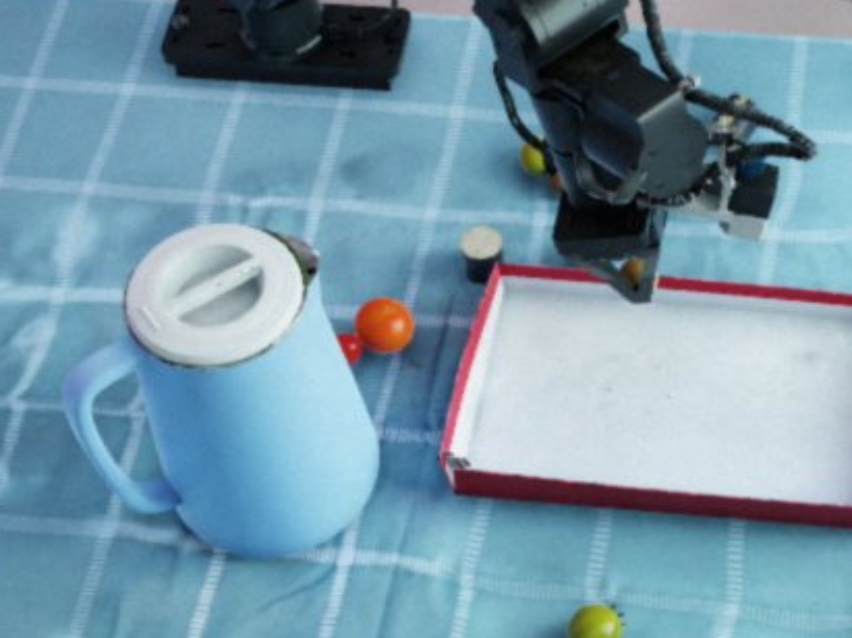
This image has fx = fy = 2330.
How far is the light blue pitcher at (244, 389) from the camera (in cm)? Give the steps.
Actual size ≈ 18.3 cm
Edge pixels: (79, 442), (344, 358)
Size in pixels = √((344 − 79)² + (442 − 358)²) = 278 px
Distance from the camera = focal length × actual size / size in pixels = 2330 × 18.3 / 278 = 153.4 cm
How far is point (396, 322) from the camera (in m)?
1.706
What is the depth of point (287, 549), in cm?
161.6
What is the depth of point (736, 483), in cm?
163.4
